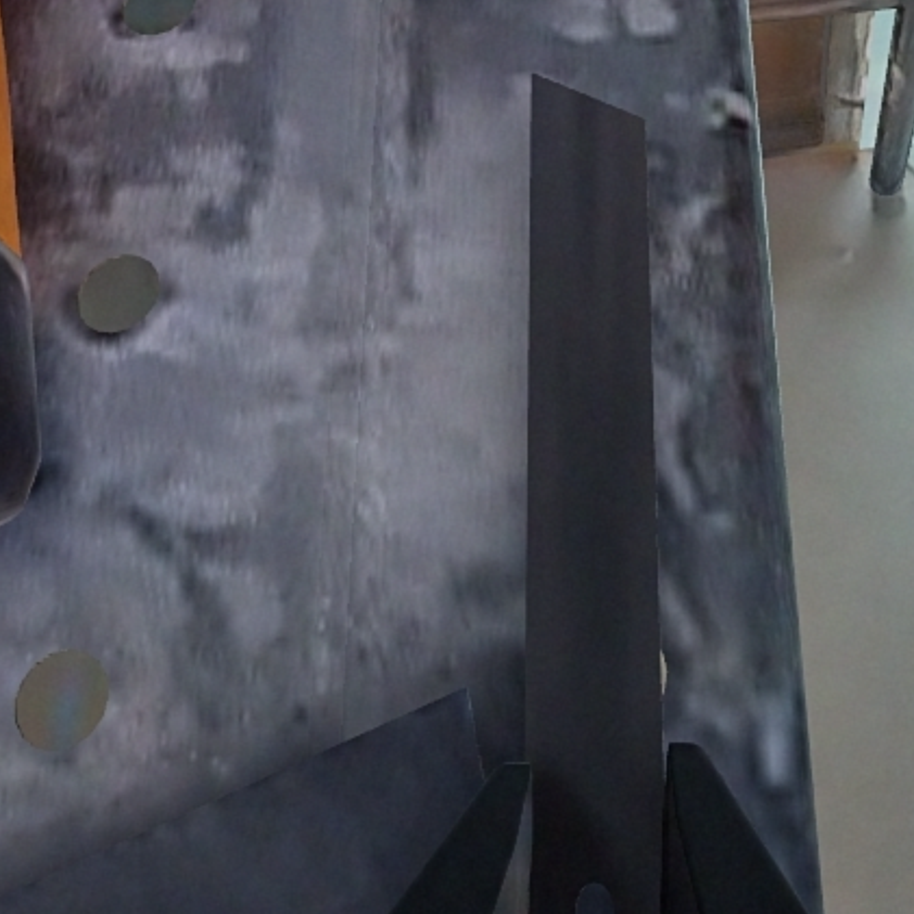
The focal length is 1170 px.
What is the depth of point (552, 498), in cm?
12.4
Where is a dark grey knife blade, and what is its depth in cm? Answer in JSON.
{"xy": [589, 207], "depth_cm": 13.4}
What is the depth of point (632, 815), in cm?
11.2
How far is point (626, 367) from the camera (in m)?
0.127
